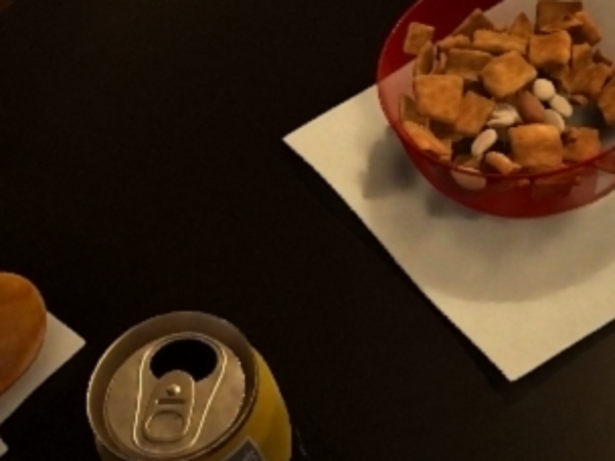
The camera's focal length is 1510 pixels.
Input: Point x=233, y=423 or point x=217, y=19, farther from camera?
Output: point x=217, y=19
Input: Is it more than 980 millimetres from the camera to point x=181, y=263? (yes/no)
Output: no
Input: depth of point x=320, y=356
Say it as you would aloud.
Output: six hundred two millimetres
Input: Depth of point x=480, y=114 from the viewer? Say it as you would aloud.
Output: six hundred eighteen millimetres
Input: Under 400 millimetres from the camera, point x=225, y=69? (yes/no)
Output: no
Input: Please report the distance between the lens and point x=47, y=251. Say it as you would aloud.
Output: six hundred sixty-six millimetres
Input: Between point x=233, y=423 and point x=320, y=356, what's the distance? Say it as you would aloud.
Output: one hundred seventy-six millimetres
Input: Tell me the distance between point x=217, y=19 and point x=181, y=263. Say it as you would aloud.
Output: one hundred forty-six millimetres
